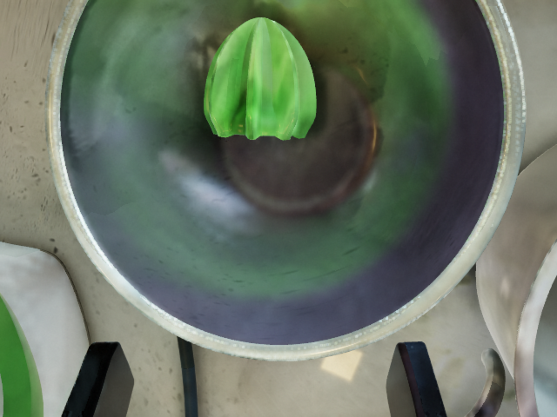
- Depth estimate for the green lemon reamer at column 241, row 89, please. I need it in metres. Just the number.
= 0.222
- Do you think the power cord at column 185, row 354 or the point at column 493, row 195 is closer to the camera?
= point at column 493, row 195
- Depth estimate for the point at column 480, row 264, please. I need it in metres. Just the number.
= 0.234
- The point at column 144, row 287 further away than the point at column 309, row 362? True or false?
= False.
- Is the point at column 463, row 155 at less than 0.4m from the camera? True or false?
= True.
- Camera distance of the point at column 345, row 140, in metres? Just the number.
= 0.257
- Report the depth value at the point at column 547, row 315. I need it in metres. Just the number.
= 0.244
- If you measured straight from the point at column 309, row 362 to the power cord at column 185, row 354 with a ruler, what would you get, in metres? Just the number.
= 0.076
